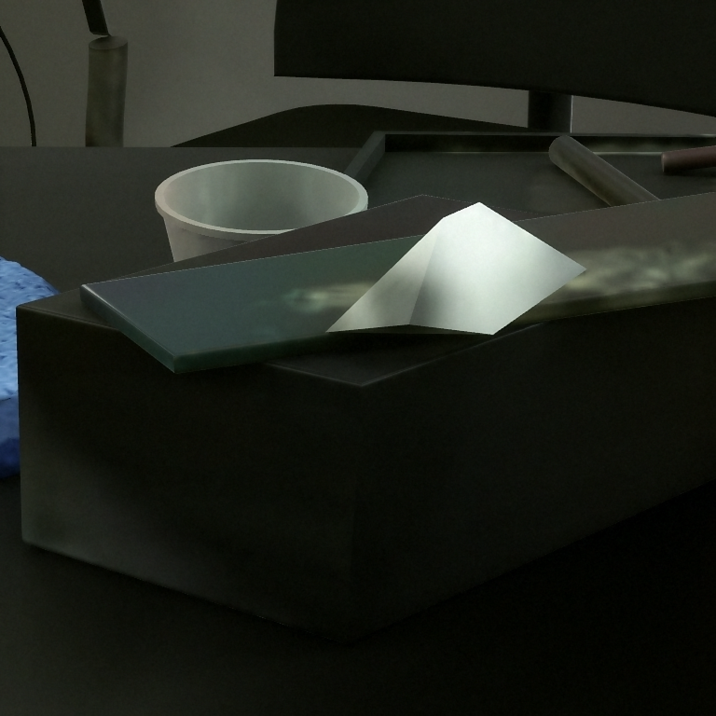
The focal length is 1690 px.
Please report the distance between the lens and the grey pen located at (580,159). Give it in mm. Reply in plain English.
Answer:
Approximately 630 mm.
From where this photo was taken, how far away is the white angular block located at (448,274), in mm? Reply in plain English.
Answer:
The white angular block located at (448,274) sits about 345 mm away.
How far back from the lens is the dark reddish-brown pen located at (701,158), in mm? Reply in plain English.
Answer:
About 644 mm.
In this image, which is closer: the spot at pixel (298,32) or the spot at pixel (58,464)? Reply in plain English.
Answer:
That would be the spot at pixel (58,464).
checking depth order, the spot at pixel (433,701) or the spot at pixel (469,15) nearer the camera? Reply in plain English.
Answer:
The nearer one is the spot at pixel (433,701).
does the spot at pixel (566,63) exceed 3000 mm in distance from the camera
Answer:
no
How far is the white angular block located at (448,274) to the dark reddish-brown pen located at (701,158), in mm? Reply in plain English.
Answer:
Just about 326 mm.
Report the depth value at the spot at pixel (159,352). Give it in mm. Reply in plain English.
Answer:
Approximately 351 mm.
